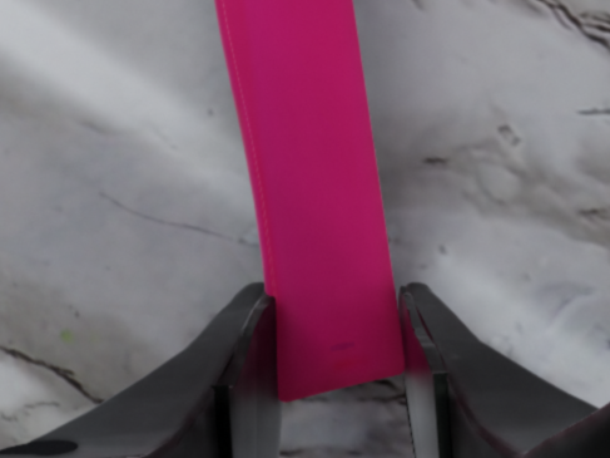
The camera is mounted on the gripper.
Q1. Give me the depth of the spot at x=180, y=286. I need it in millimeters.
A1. The camera is 194 millimeters from the spot at x=180, y=286.

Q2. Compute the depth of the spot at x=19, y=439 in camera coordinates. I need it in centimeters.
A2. That's 19.5 centimeters.

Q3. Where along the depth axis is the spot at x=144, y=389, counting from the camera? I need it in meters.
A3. Around 0.096 meters.

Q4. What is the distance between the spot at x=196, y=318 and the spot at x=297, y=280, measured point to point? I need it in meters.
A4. Approximately 0.062 meters.

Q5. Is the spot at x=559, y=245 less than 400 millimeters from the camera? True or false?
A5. True

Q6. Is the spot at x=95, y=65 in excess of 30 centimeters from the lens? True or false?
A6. False

